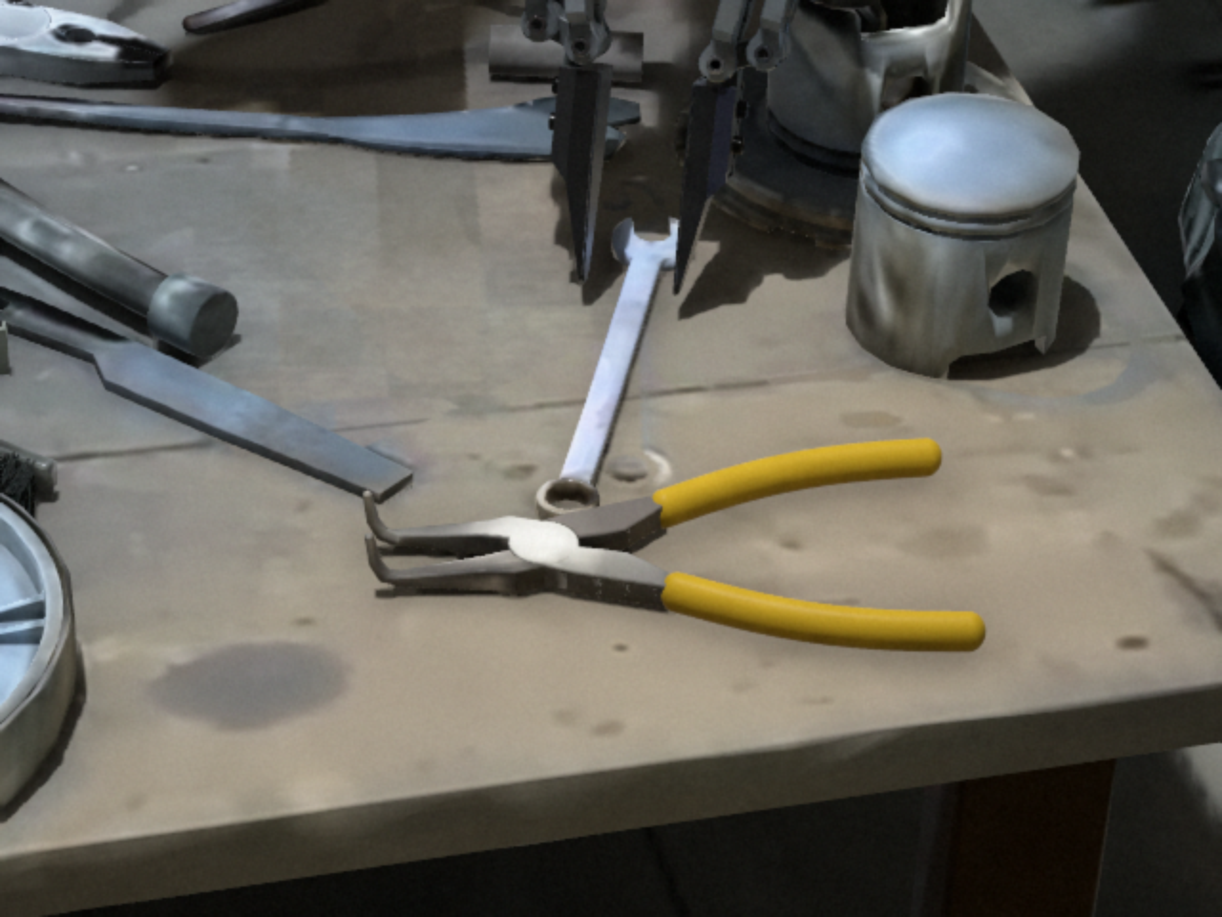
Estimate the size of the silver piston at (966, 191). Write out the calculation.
Real size: about 7.8 cm
Edges: (948, 372), (976, 93)
Apparent size = sqrt((976 - 948)^2 + (372 - 93)^2) = 280 px
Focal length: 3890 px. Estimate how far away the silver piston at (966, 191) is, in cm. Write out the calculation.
Distance from the camera = focal length * real size / apparent size = 3890 * 7.8 / 280 = 108.4 cm
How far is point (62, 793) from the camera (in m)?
0.91
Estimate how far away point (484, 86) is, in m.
1.18
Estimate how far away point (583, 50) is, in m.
1.06
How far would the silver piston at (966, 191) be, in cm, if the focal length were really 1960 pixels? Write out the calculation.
Distance from the camera = focal length * real size / apparent size = 1960 * 7.8 / 280 = 54.6 cm
